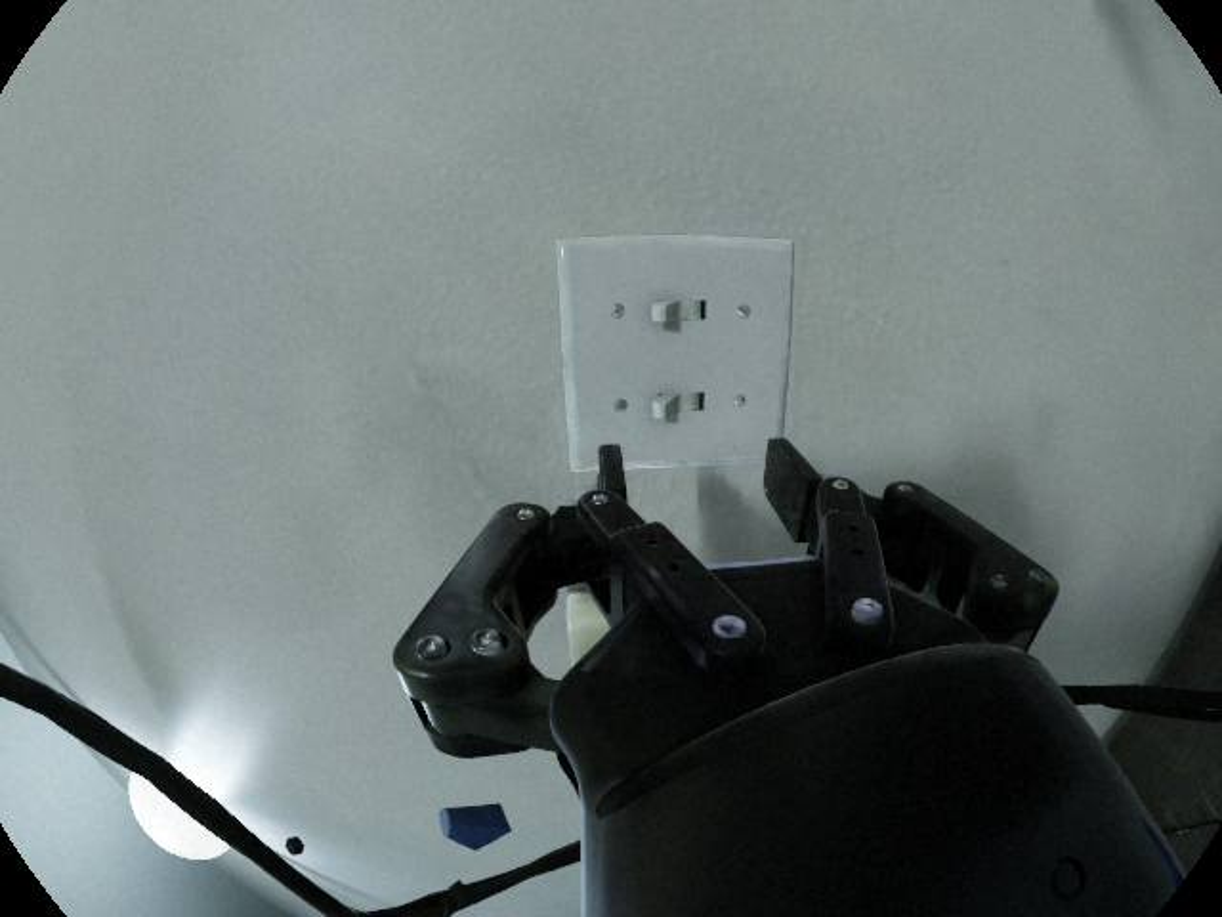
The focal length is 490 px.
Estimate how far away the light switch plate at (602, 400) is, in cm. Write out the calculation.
True span ~ 11.3 cm
Opposite edges: (561, 354), (790, 344)
Span in the image = sqrt((790 - 561)**2 + (354 - 344)**2) = 229 px
Depth = focal length * true span / span in the image = 490 * 11.3 / 229 = 24.2 cm
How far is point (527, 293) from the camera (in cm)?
22.0
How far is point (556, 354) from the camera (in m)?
0.232
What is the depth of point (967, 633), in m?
0.072
